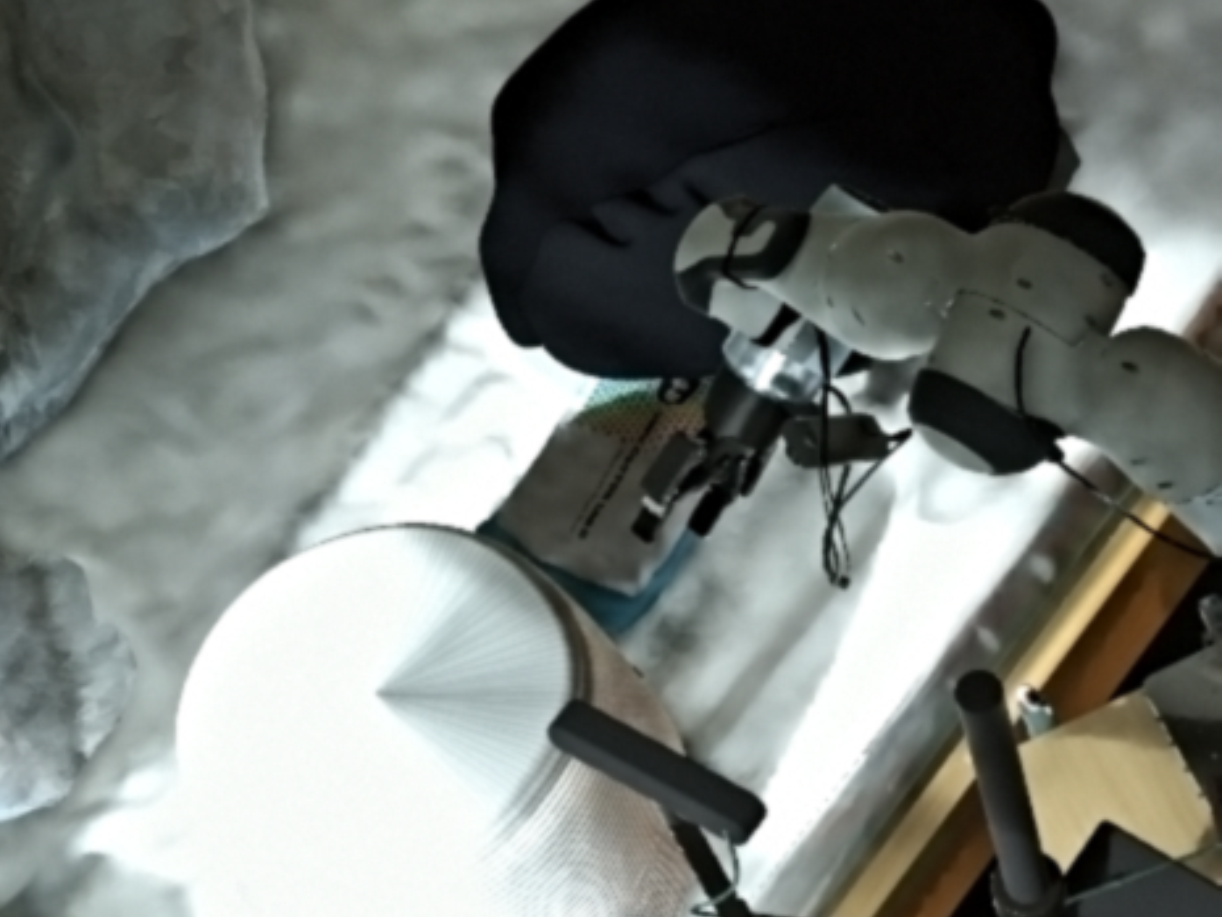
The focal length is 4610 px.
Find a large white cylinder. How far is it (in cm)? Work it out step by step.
Location: (479, 839)
Edge pixels: (247, 904), (638, 671)
Size in pixels = √((638 − 247)² + (904 − 671)²) = 455 px
Physical size ≈ 37.9 cm
Depth = focal length × physical size / size in pixels = 4610 × 37.9 / 455 = 384.0 cm
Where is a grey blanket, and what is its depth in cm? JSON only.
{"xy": [45, 103], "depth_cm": 435.8}
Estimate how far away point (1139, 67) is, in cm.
423.5
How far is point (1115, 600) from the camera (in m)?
4.223
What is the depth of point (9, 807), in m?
4.098
